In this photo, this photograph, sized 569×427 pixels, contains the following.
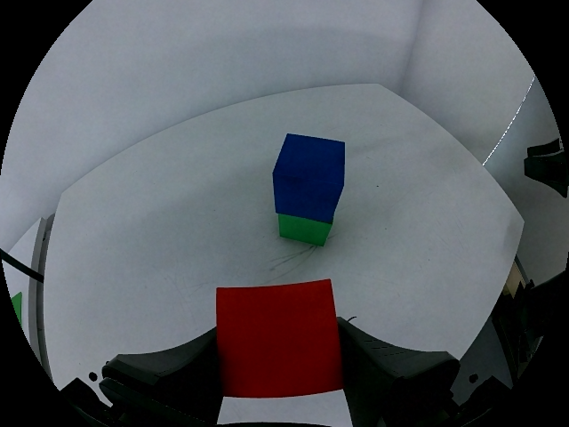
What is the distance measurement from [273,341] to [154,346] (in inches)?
7.14

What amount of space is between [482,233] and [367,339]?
33.1 centimetres

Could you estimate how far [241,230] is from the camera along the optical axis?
223mm

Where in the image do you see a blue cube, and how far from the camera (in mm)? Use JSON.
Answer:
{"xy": [298, 166], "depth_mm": 136}

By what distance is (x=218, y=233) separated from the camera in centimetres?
22.1

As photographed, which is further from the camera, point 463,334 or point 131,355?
point 463,334

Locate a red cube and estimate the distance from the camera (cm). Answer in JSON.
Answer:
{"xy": [269, 358], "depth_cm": 6.3}

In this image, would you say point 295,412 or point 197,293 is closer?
point 295,412

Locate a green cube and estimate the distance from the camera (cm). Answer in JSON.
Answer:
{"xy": [319, 231], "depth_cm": 18.4}

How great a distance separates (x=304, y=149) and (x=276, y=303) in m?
0.113

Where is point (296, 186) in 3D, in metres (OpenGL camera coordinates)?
(0.009, 0.019, -0.139)

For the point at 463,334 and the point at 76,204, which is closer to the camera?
the point at 463,334

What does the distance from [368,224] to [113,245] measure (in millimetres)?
352

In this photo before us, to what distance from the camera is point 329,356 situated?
6.3cm

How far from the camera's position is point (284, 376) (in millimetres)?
59

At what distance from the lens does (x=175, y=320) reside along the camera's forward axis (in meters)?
0.164

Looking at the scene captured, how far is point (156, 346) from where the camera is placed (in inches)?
5.74

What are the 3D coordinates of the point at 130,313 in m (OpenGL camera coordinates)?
(-0.182, -0.118, -0.162)

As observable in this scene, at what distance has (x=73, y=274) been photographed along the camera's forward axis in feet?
0.577

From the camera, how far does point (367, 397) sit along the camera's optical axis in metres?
0.039
